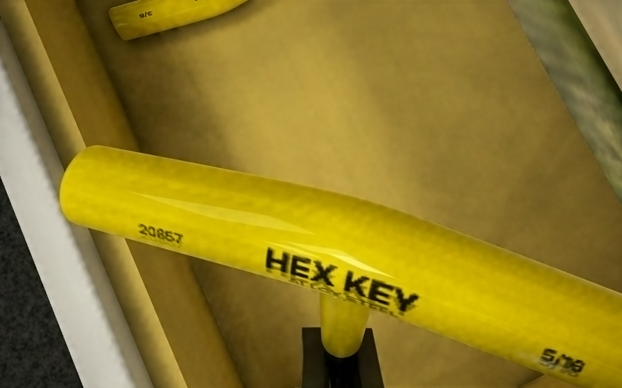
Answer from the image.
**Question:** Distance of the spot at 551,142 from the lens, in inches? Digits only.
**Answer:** 13.8

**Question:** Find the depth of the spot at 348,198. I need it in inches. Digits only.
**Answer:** 4.4

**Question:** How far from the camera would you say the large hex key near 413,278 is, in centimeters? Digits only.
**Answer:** 10.3

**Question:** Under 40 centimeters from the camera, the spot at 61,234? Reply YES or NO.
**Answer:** YES

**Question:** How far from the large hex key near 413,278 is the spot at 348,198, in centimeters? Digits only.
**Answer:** 1.9

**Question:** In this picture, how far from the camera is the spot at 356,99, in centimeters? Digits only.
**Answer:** 36.0

